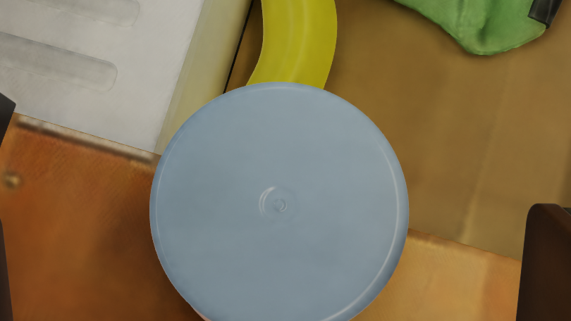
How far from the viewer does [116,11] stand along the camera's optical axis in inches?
6.92

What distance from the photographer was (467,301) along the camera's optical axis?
16.2 cm

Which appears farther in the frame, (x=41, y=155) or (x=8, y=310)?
(x=41, y=155)

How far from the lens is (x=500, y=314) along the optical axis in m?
0.162

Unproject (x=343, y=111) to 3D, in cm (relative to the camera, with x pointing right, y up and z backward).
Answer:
(0.9, 0.7, -10.1)

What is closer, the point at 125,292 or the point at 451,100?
the point at 125,292

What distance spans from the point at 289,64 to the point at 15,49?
103 millimetres

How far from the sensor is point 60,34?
0.566ft

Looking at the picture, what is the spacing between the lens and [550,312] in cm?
7.3

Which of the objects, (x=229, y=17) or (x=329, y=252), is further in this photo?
(x=229, y=17)

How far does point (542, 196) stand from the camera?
0.251 metres

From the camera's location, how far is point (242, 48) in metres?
0.281

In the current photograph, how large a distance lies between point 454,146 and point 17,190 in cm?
16.1

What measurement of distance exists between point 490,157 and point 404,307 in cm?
11.2

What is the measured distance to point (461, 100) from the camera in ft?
0.856

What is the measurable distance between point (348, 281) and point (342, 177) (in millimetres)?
15

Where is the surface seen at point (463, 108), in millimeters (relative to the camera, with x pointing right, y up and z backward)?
(68, 20, -260)
